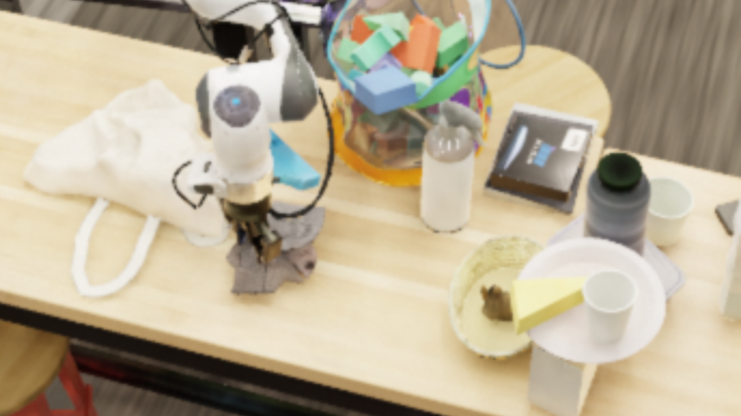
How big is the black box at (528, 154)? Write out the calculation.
Actual size ~ 14.0 cm
Edge pixels: (500, 148), (581, 167)
Size in pixels = sqrt((581 - 500)**2 + (167 - 148)**2) = 83 px
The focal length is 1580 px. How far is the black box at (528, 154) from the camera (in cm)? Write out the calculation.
Depth = focal length * actual size / size in pixels = 1580 * 14.0 / 83 = 266.5 cm
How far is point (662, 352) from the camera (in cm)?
245.5
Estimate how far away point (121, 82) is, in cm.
288.0
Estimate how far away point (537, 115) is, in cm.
278.0
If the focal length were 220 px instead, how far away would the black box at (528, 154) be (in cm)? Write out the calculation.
Depth = focal length * actual size / size in pixels = 220 * 14.0 / 83 = 37.1 cm
